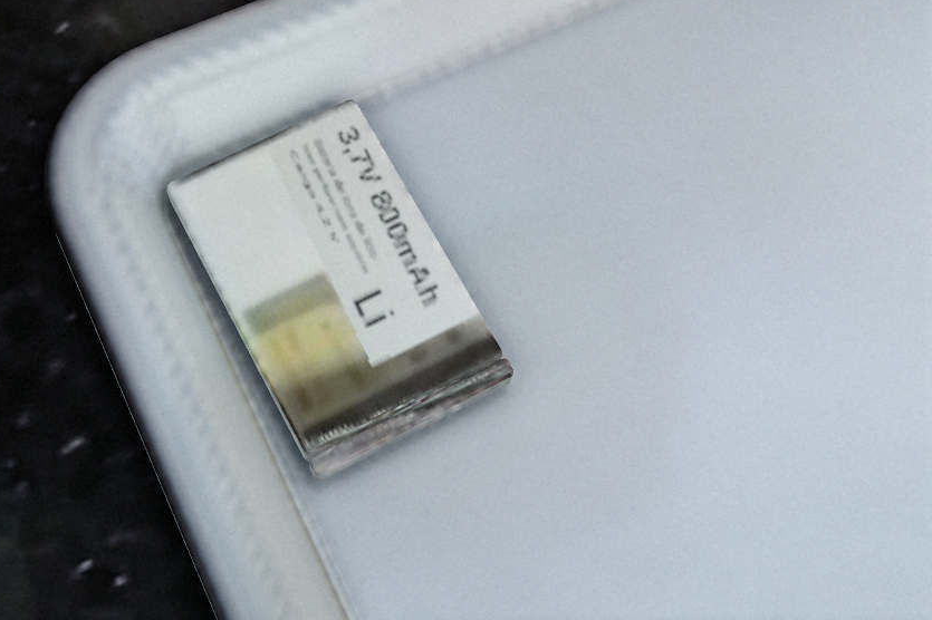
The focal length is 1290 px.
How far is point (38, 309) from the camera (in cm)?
20.5
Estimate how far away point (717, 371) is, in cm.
19.9
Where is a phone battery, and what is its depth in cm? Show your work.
Position in the image: (324, 189)
Opposite edges: (265, 138), (417, 431)
Span in the image = √((417 − 265)² + (431 − 138)²) = 330 px
Real span ≈ 5.3 cm
Depth = focal length × real span ÷ span in the image = 1290 × 5.3 ÷ 330 = 20.7 cm
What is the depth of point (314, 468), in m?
0.19
